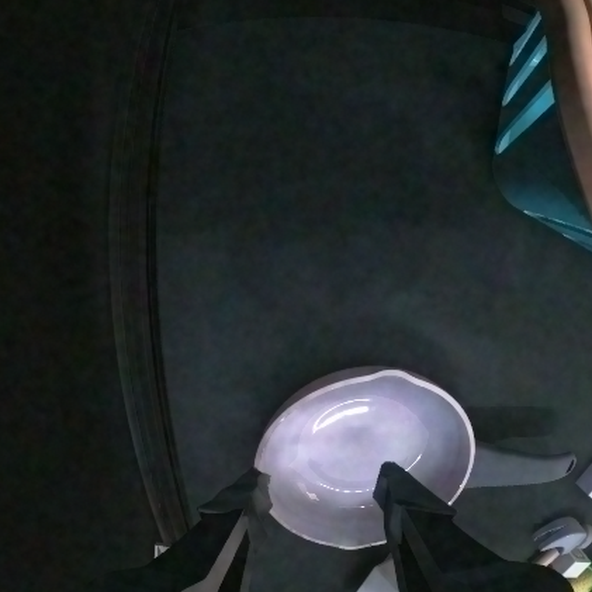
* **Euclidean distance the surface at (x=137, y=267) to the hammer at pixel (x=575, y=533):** 0.377 m
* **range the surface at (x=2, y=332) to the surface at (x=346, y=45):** 0.210 m
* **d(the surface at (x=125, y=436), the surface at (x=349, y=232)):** 0.180 m
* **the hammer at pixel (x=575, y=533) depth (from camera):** 0.167 m
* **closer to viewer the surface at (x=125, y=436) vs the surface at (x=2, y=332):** the surface at (x=2, y=332)
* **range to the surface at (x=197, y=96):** 0.163 m
